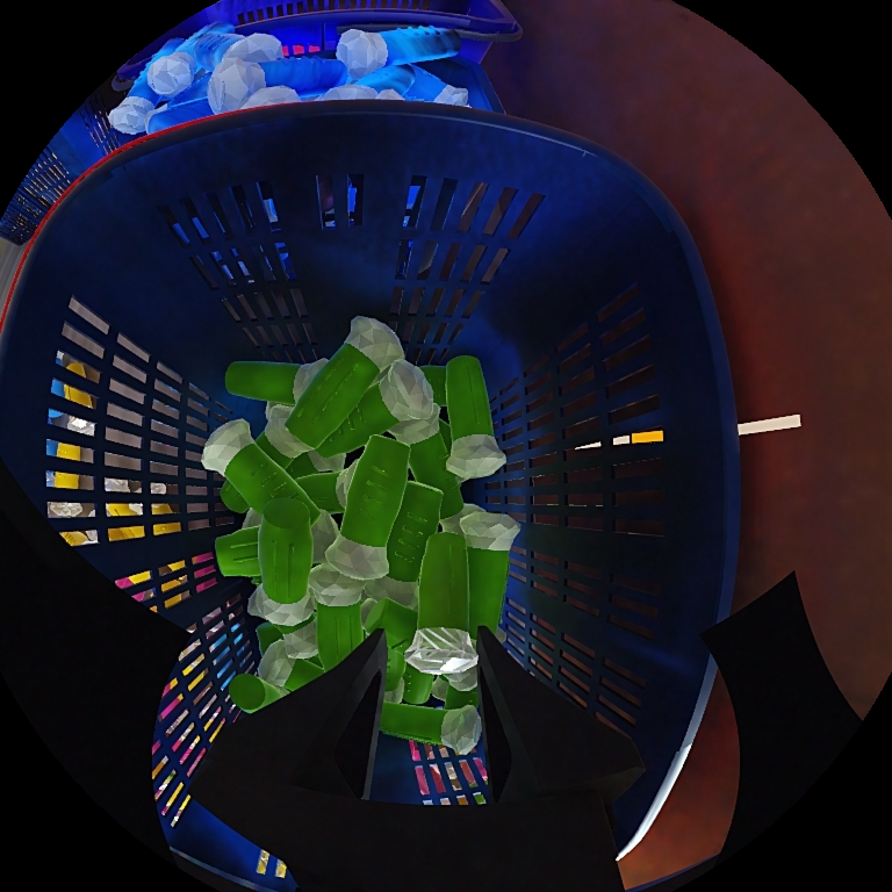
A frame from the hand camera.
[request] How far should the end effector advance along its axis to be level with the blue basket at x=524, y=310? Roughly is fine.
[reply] 4 centimeters
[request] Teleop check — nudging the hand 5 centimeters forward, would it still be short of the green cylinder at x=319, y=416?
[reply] no
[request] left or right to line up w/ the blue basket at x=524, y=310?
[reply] right
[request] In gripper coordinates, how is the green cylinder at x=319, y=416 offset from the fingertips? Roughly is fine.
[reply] 4 centimeters to the left, 8 centimeters up, 3 centimeters forward
